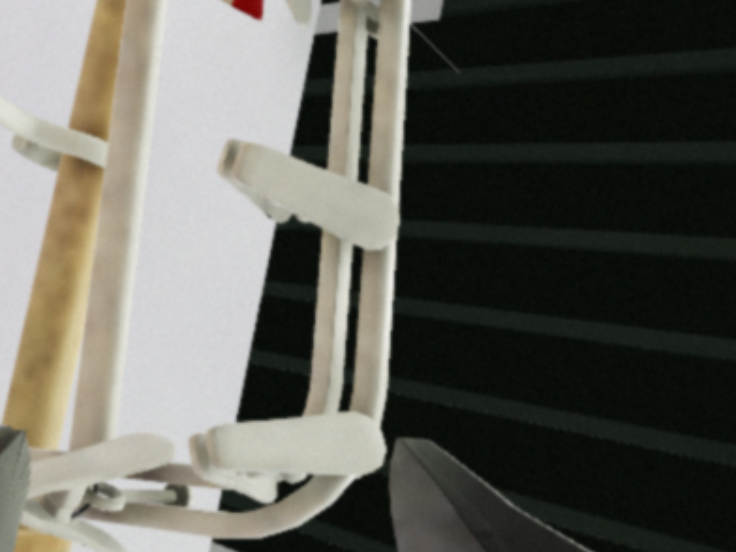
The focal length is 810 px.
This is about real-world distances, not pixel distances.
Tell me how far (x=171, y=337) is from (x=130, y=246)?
48.7 centimetres

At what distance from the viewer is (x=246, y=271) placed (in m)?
0.829

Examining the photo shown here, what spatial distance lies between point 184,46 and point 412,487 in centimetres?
66.6

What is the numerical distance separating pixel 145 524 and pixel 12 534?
0.385ft

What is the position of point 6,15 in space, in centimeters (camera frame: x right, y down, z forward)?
(-26.3, -19.1, 56.7)

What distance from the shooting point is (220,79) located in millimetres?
772

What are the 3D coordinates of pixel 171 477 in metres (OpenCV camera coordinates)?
(-0.060, 0.062, 0.241)

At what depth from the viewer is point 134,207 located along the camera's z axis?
273mm

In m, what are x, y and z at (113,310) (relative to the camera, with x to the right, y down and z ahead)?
(-0.085, 0.011, 0.263)

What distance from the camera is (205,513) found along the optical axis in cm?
23.6

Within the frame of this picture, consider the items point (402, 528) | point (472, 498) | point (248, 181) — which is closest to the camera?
point (472, 498)

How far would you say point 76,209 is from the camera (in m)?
0.384

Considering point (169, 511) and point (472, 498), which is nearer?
point (472, 498)

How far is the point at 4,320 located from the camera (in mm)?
584

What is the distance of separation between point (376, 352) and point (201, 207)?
55.9 cm

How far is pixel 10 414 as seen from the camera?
370 millimetres

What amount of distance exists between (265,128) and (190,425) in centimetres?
31.1

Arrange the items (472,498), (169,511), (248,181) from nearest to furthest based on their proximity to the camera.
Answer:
(472,498) → (248,181) → (169,511)

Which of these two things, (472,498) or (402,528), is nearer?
(472,498)

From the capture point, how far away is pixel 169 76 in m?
0.714

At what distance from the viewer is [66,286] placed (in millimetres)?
379

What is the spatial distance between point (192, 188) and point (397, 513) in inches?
25.31
